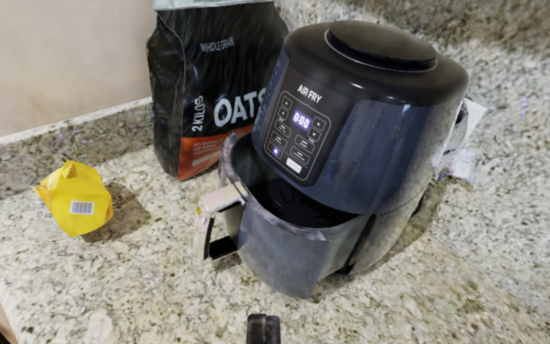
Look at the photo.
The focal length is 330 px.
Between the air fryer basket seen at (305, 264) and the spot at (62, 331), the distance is 0.320 m.
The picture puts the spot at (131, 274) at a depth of 0.482 m.
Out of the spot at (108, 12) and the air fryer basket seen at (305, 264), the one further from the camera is the spot at (108, 12).
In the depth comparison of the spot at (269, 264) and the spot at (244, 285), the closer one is the spot at (269, 264).
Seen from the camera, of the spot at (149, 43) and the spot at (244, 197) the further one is the spot at (149, 43).
